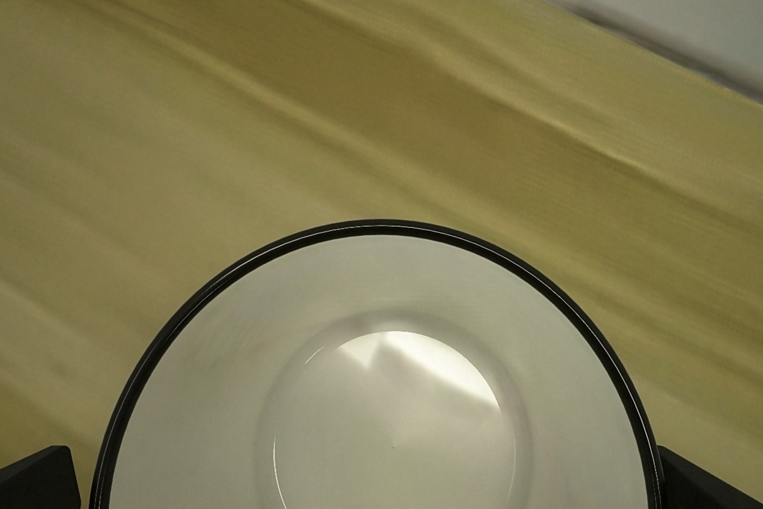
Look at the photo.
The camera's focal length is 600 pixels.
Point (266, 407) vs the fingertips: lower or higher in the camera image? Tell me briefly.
In the camera image, point (266, 407) appears higher than the fingertips.
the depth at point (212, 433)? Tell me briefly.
I'd estimate 13.1cm.
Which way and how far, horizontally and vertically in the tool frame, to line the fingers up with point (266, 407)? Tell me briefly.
Move the gripper 3.1cm left and 2.9cm down.
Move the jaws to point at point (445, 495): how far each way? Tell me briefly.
Correction is 2.0cm right and 5.0cm down.
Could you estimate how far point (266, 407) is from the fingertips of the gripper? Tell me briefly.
Approximately 7.2cm.
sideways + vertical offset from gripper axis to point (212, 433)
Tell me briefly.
Shift 3.4cm left and 1.0cm down.
